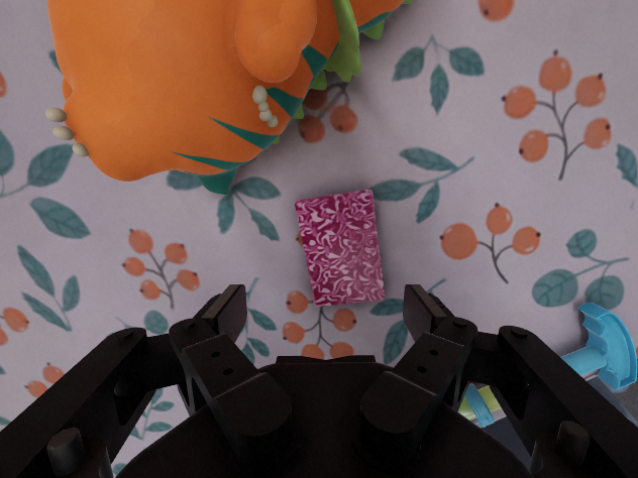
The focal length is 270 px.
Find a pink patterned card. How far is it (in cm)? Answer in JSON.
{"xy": [326, 238], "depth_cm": 20.5}
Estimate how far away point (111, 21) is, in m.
0.09
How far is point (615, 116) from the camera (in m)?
0.18
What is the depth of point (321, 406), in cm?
6.6
